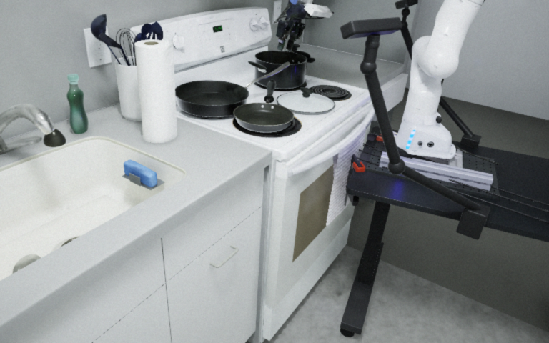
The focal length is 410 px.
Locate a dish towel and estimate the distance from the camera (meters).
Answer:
[339, 187], 1.576 meters

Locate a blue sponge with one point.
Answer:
[129,166]

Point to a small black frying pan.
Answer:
(282,116)

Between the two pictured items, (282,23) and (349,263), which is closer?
(282,23)

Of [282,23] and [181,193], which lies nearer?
[181,193]

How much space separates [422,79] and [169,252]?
1.03 metres

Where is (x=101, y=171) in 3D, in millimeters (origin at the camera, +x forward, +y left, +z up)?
(1322, 555, 1)

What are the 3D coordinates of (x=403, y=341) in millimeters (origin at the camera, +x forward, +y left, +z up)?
(1778, -555, -734)

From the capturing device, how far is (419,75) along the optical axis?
1.46m

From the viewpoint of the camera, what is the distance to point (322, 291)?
2005 millimetres

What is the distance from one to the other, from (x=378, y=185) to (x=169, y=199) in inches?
30.27

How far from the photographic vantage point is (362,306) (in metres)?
1.80

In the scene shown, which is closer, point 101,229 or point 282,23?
point 101,229

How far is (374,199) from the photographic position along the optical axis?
140.5 cm

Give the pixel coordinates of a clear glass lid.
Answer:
(314, 101)

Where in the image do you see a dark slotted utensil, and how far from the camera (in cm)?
[148, 28], 126.4 cm

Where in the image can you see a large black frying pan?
[222,101]

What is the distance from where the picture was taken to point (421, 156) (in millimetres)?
1628

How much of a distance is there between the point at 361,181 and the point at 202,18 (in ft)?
2.83

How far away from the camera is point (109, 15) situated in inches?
53.82

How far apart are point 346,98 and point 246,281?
83.5 centimetres

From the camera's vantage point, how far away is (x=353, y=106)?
1.64 meters

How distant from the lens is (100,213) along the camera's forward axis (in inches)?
48.97
